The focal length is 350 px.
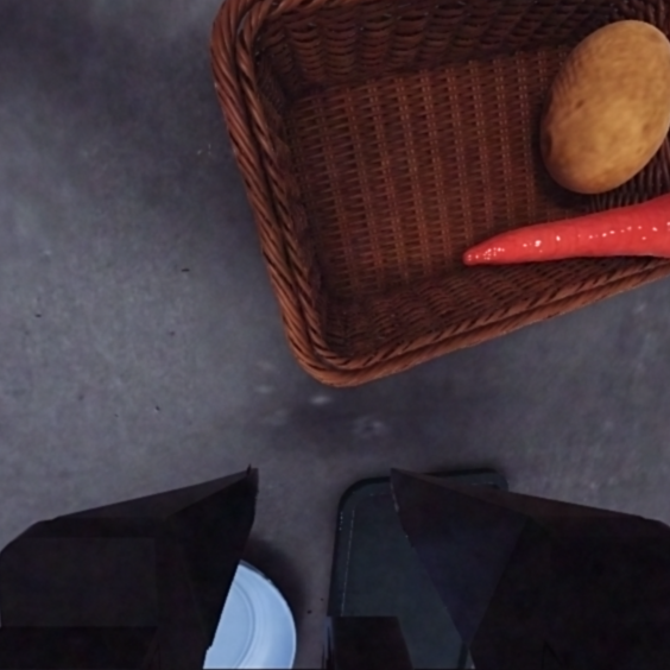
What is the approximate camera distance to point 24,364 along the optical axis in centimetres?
18.8

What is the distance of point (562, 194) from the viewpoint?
0.924 feet

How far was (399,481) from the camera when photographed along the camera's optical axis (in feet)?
0.427

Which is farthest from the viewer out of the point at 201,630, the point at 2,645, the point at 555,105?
the point at 555,105

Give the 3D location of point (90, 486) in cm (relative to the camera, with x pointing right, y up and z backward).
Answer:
(-16.5, -10.1, -21.5)

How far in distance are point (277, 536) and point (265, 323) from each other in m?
0.172

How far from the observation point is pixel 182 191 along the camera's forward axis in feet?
0.657

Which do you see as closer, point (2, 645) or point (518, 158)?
point (2, 645)

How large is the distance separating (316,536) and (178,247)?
9.71 inches

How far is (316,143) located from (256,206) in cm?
8.3

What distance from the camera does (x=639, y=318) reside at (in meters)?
0.357

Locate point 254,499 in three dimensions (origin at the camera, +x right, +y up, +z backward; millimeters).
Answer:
(-31, -61, -126)

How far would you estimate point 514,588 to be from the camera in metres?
0.076

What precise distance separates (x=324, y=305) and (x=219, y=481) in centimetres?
13.0

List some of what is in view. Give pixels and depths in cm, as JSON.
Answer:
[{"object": "yellowish-brown oval produce", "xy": [601, 138], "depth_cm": 21.5}, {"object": "red carrot", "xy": [669, 221], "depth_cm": 22.9}]

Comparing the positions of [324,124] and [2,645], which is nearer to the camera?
[2,645]

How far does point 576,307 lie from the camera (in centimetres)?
24.1

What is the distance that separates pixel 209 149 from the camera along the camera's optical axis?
0.201 m
